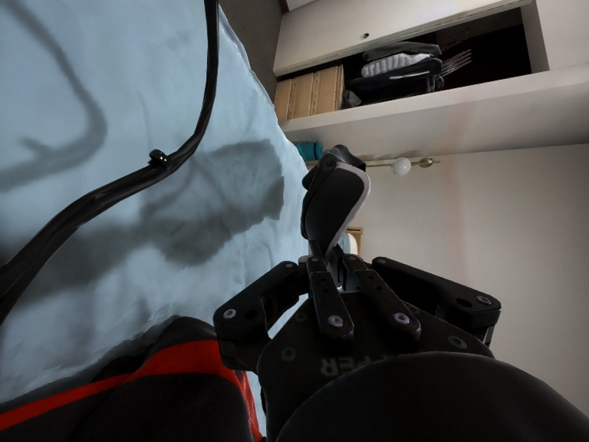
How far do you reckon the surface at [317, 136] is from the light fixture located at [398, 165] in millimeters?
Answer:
Going straight from the surface at [317, 136] to the light fixture located at [398, 165] covers 812 millimeters.
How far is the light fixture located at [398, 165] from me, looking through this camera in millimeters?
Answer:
The photo places the light fixture located at [398, 165] at a depth of 1583 millimeters.
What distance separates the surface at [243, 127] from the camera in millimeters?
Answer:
The estimated depth of the surface at [243, 127] from the camera is 292 millimeters.
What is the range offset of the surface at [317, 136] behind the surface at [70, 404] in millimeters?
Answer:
From the viewpoint, the surface at [317, 136] is farther than the surface at [70, 404] by approximately 1691 millimeters.
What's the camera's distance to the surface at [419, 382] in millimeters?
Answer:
The surface at [419, 382] appears at a camera distance of 31 millimeters.
